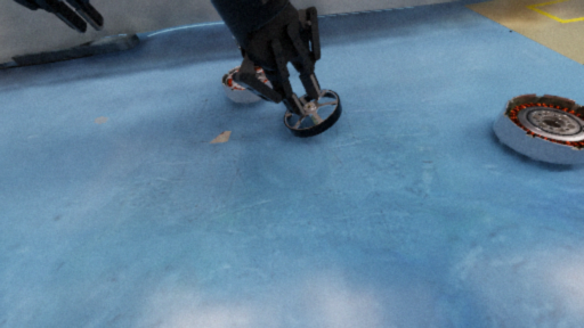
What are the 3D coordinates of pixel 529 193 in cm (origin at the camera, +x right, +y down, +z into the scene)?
(25.0, 3.1, 23.1)

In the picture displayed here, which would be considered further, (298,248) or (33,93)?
(33,93)

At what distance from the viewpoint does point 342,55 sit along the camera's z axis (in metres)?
0.481

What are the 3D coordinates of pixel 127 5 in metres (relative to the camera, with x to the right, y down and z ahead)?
(-0.494, -0.477, 0.660)

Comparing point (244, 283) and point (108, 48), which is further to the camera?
point (108, 48)

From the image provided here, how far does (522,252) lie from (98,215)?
1.481 ft

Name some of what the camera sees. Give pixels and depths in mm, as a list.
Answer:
- motor housing (514,124): 248 mm

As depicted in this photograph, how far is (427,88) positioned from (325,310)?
1.211 feet

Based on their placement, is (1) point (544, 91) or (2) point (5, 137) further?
(2) point (5, 137)

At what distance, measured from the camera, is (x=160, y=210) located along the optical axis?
268mm

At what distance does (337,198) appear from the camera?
0.825 feet

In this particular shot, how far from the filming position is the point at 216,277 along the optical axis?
210mm

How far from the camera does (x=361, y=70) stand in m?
0.432

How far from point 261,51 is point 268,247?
208mm

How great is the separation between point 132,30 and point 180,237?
77.3cm

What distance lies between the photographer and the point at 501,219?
217 mm

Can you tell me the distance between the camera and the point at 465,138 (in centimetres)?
28.9

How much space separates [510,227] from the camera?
0.211m
